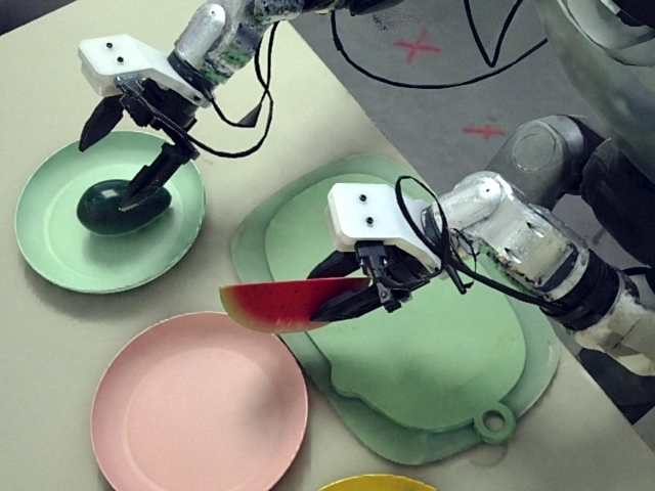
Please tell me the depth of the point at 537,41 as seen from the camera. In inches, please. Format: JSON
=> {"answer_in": 80.7}
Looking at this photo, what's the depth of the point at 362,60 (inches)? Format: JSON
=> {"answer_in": 80.6}
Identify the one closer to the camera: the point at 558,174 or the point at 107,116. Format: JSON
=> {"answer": "point at 107,116"}
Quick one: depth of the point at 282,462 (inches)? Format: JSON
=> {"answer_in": 31.4}
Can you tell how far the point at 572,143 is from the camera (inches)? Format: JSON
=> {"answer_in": 42.4}
